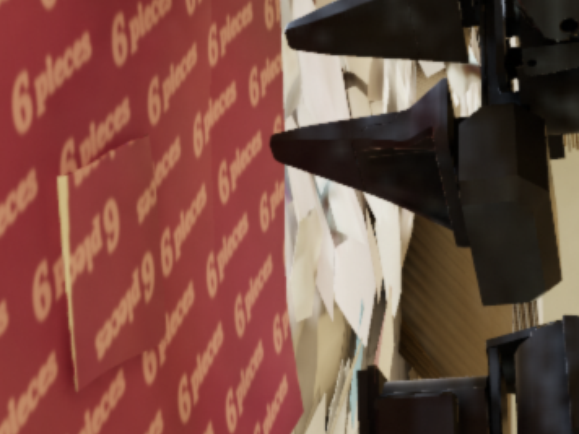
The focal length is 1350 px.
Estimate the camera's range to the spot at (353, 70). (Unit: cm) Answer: 101.7 cm
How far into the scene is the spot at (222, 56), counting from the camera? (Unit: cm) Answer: 58.2 cm
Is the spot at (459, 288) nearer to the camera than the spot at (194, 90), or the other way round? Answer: the spot at (194, 90)
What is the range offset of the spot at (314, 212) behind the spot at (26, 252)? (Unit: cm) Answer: 36.7 cm
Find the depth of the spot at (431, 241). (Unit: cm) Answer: 131.8 cm
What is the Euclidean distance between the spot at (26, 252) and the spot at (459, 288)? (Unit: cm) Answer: 90.1 cm
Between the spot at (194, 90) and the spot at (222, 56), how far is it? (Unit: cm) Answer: 4.0 cm
